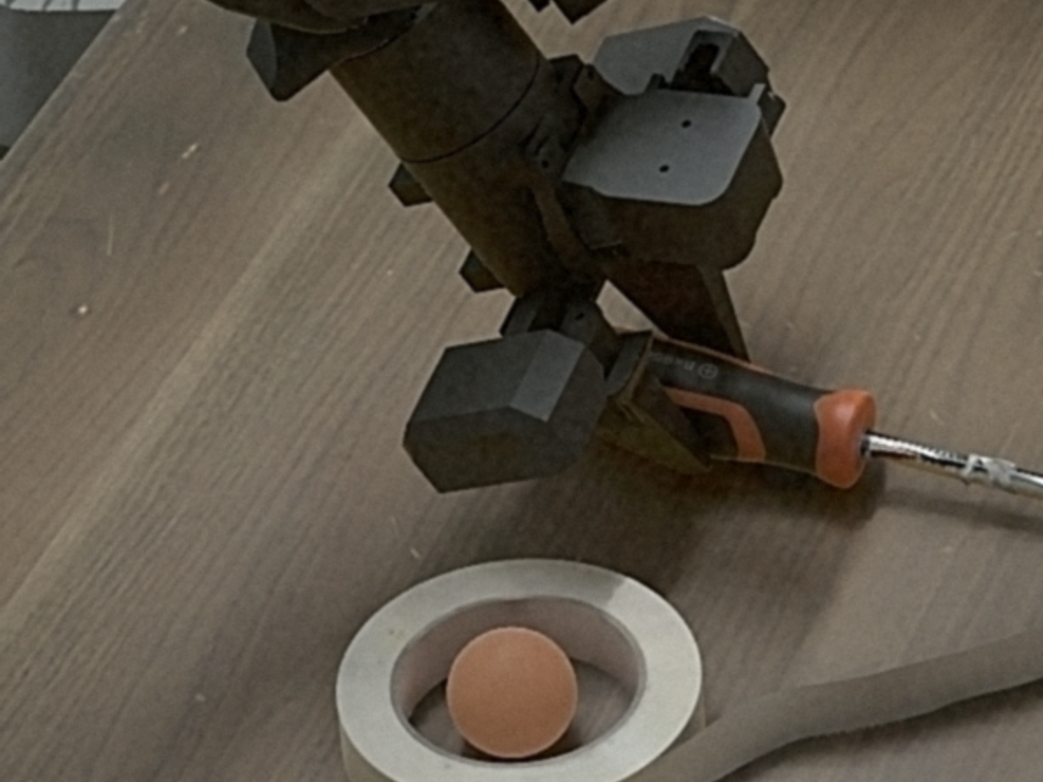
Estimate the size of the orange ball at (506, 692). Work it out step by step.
Real size: about 4.1 cm
Edges: (446, 692), (577, 692)
Size in the image = 577 - 446 = 131 px
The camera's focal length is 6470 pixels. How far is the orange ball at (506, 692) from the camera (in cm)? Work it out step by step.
Depth = focal length * real size / size in the image = 6470 * 4.1 / 131 = 202.5 cm
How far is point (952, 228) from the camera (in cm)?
224.7
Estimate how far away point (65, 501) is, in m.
2.15
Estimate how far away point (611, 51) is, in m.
2.16
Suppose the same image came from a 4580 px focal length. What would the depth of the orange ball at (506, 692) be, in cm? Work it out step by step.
Depth = focal length * real size / size in the image = 4580 * 4.1 / 131 = 143.3 cm
